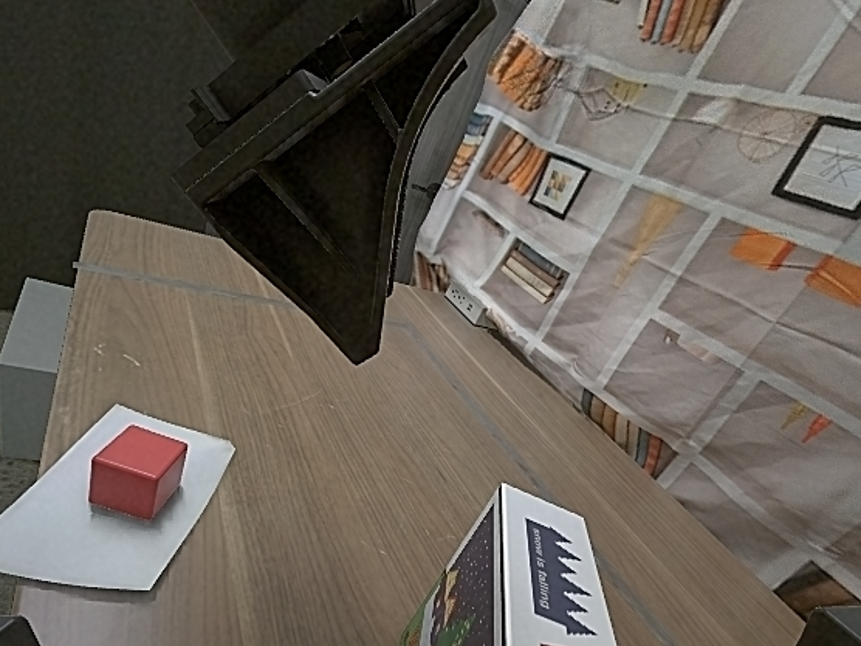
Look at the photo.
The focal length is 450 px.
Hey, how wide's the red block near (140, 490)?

61mm

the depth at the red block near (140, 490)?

293mm

